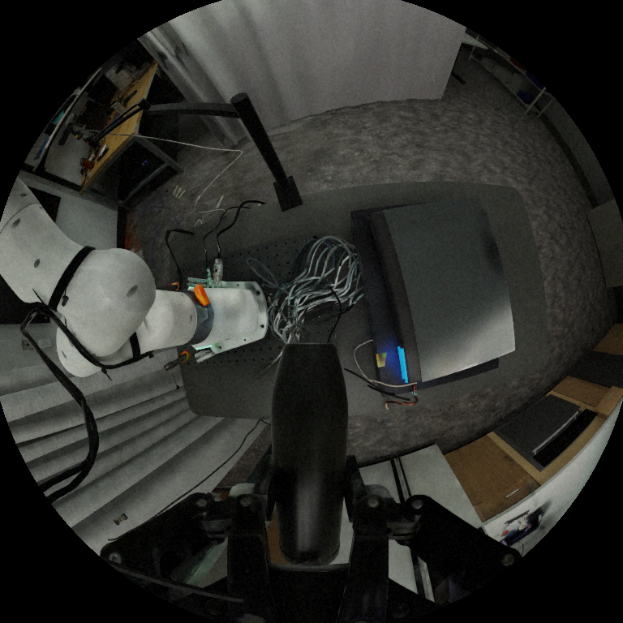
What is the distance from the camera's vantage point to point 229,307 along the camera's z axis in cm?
44.8

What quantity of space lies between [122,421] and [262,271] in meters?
0.695

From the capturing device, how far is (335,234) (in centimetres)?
53.7

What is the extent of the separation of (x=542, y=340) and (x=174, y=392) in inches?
54.60

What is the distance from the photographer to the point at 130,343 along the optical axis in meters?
0.275

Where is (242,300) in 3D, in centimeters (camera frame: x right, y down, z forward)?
(-14.8, -2.4, 46.6)

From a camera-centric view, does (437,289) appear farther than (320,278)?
No

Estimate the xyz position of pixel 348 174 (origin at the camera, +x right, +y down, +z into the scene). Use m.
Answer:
(0.287, -1.070, 1.496)

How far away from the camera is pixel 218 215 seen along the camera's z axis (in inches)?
64.88

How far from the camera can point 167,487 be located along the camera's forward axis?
48.6 cm

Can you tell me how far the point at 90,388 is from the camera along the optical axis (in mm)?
378

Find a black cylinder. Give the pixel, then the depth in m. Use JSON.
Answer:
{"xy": [302, 411], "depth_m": 0.086}

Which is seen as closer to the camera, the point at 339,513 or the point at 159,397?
the point at 339,513

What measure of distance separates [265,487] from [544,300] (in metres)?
0.843

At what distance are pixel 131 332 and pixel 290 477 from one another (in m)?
0.255

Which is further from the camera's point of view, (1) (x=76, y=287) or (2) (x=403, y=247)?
(2) (x=403, y=247)

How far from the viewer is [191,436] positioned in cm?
70.3

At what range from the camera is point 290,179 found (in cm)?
55.2
